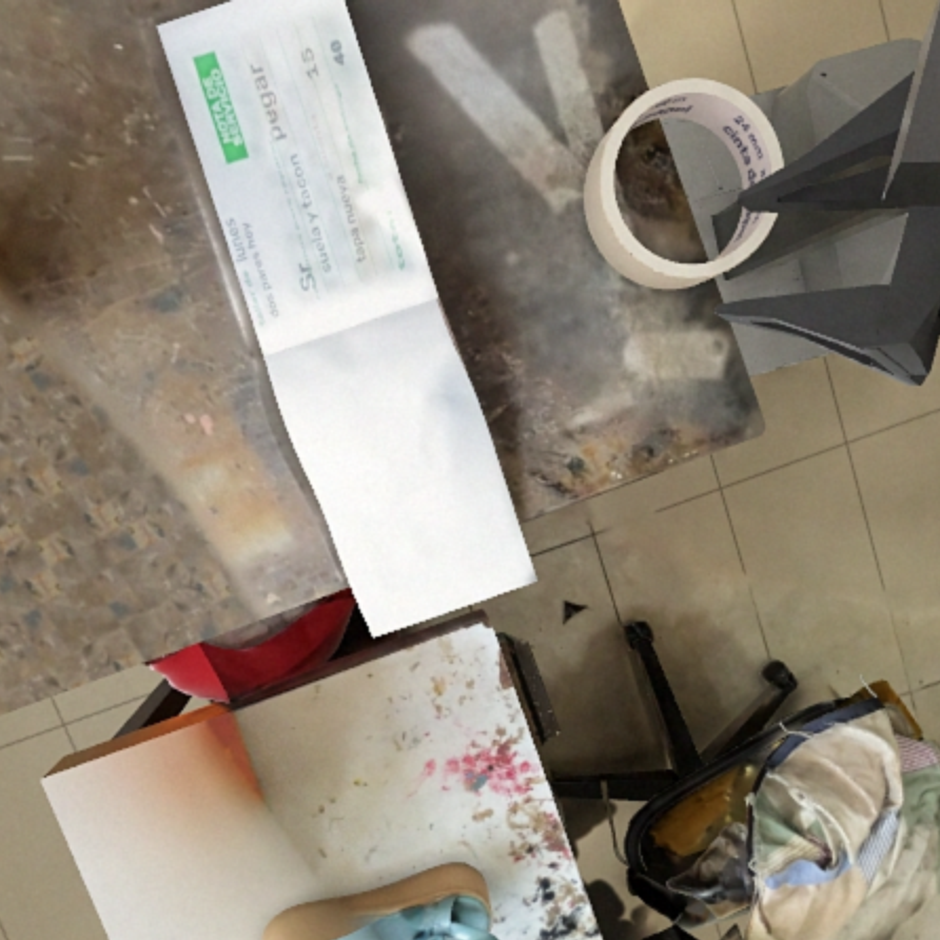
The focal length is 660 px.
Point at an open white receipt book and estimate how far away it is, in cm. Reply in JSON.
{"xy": [384, 431], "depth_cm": 34.4}
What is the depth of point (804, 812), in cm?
89.5
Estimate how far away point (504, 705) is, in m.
0.755
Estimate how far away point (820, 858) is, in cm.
87.1
